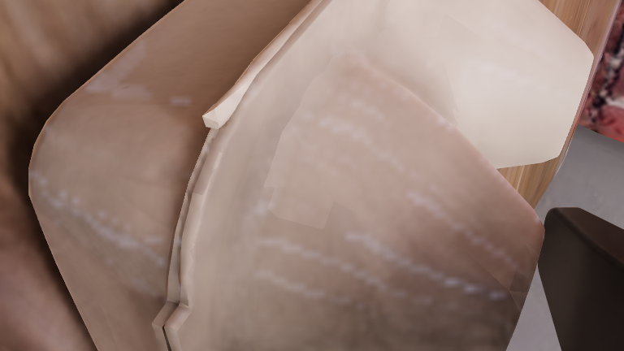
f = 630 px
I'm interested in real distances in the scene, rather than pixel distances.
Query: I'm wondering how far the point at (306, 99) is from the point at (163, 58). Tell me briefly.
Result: Best guess: 1.0 inches.
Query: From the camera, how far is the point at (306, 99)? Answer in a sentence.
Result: The camera is 3.0 inches from the point at (306, 99).
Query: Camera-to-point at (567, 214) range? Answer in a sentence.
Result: I'd say 3.3 inches.
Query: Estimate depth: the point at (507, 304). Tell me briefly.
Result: Around 3.0 inches.
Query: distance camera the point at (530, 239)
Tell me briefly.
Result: About 3.1 inches from the camera.
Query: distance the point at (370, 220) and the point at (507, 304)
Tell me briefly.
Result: Around 0.8 inches.
